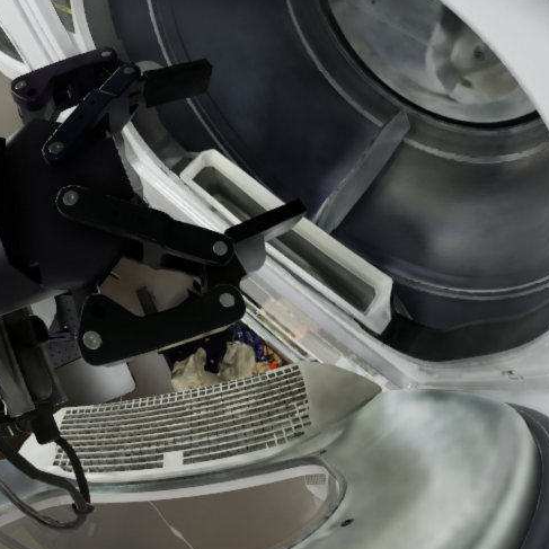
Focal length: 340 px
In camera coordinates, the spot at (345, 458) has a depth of 25.5 cm.
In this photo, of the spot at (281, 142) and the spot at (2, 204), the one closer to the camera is the spot at (2, 204).
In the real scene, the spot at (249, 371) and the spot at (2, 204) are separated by 152.3 cm, point to point.
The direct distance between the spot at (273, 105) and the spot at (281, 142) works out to 8.2 cm.
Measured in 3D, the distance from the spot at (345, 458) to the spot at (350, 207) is 51.1 cm.
